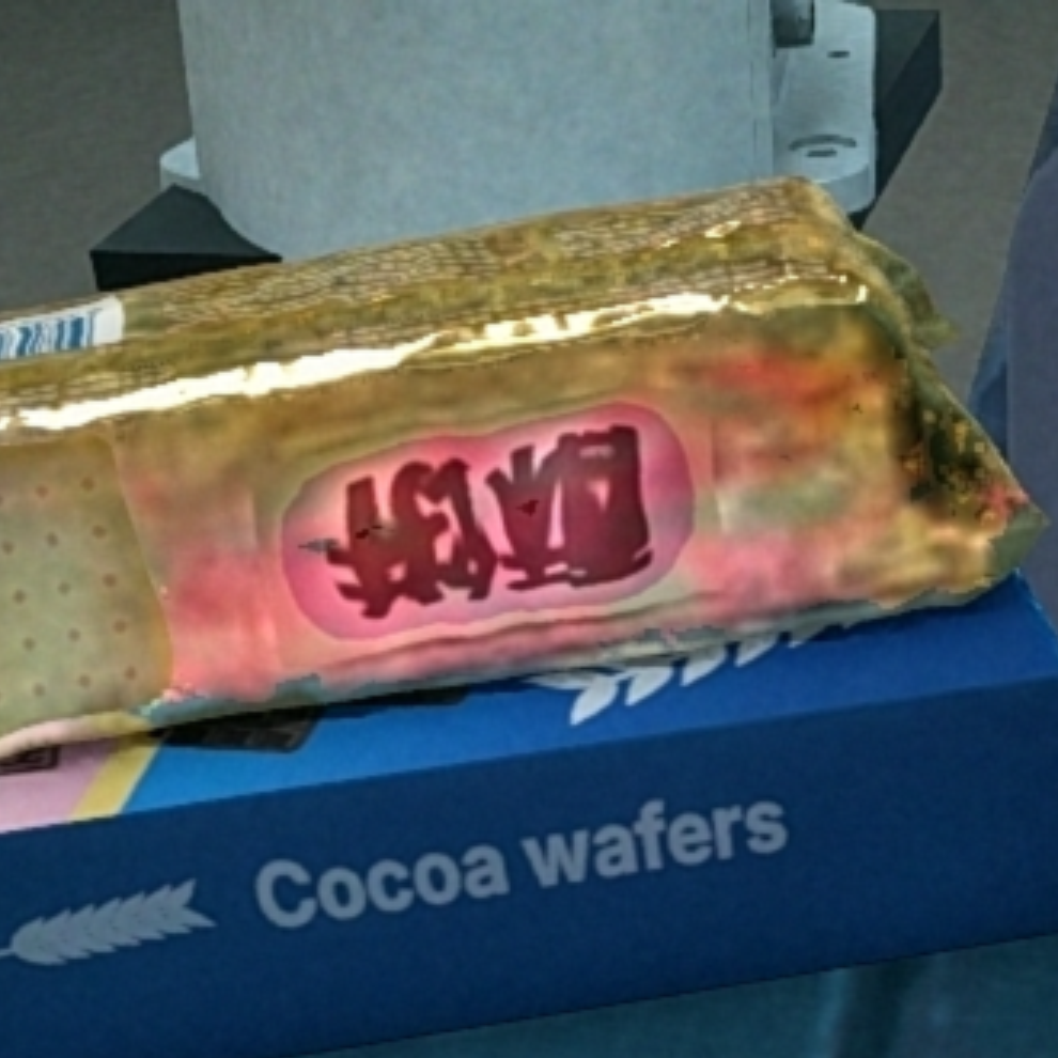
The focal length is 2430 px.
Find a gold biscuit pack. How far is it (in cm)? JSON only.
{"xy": [94, 456], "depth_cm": 32.0}
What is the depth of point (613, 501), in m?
0.337
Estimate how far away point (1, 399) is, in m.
0.321
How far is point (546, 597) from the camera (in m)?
0.341
